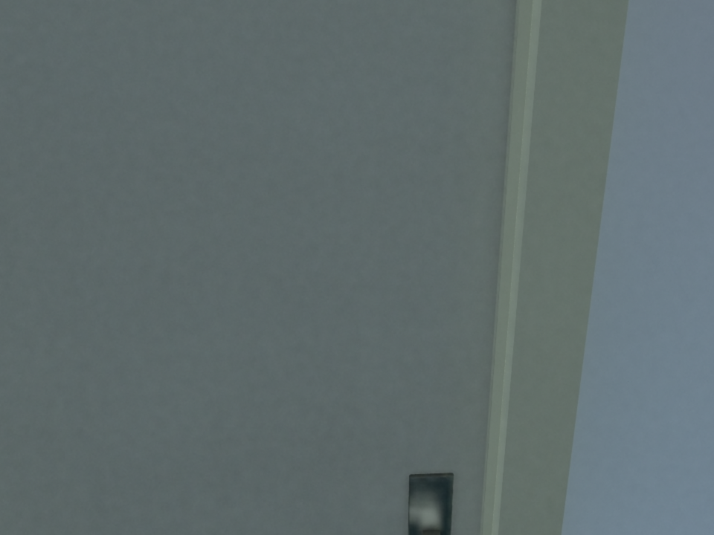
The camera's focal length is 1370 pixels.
The nearer to the camera, of the spot at <201, 95> and the spot at <33, 424>, is the spot at <201, 95>.
In this image, the depth of the spot at <52, 56> is roughly 1.60 metres.
The camera sees the spot at <367, 337> at a depth of 1.91 metres.
Depth-wise, of the spot at <341, 470> and the spot at <464, 13>, the nearer is the spot at <464, 13>.
The estimated depth of the spot at <475, 111> from the camera is 1.68 metres.
Between the spot at <33, 424> and the spot at <52, 56>, the distance is 0.62 metres.
The straight-line distance between the spot at <475, 111> and the spot at <201, 95> is 0.33 metres.
